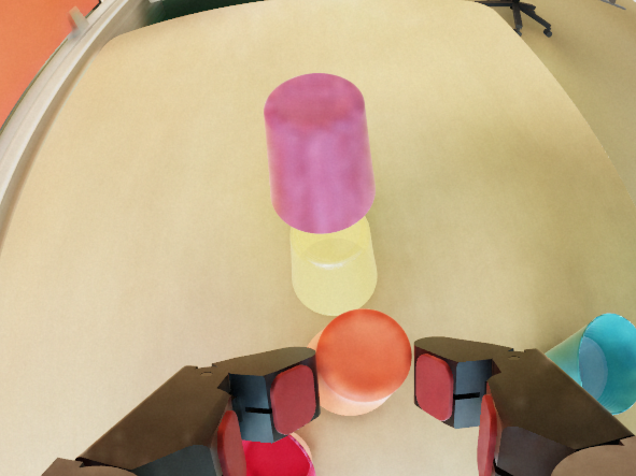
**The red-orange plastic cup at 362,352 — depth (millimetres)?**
179 millimetres.

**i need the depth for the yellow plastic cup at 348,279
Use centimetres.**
23.4 centimetres.

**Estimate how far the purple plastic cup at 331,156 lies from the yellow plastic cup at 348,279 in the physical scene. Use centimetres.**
9.6 centimetres.

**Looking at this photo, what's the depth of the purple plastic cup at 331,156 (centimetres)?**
17.1 centimetres.

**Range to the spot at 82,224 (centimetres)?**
35.7 centimetres.

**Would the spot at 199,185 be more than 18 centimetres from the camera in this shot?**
Yes.

